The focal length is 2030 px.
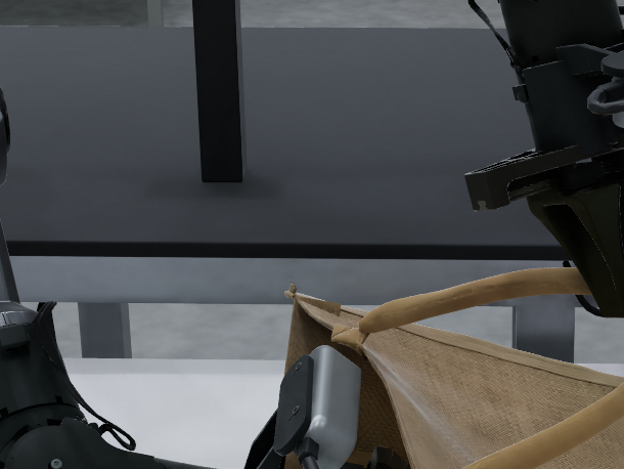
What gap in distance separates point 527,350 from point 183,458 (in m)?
0.272

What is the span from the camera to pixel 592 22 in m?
0.987

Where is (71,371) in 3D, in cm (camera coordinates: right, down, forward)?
(-16.1, 9.1, 137.0)

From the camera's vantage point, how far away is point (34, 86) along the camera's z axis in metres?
1.676

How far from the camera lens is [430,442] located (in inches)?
39.71

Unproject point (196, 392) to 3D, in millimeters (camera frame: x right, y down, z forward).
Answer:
(-75, 103, 1335)

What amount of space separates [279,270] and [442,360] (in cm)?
23.4

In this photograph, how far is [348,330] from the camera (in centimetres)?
108.5

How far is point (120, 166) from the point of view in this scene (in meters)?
1.505

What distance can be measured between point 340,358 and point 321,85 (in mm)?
646

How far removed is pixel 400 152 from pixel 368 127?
0.059 m

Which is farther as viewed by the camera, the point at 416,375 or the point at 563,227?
the point at 416,375

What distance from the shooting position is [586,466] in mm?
1148

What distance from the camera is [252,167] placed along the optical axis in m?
1.496

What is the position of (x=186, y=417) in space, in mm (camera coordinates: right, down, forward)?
(-80, 117, 1305)

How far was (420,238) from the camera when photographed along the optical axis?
1367 mm

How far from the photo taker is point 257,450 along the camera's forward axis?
3.413 feet

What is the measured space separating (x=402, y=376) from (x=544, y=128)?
18.9 cm

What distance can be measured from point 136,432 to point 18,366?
0.262 m
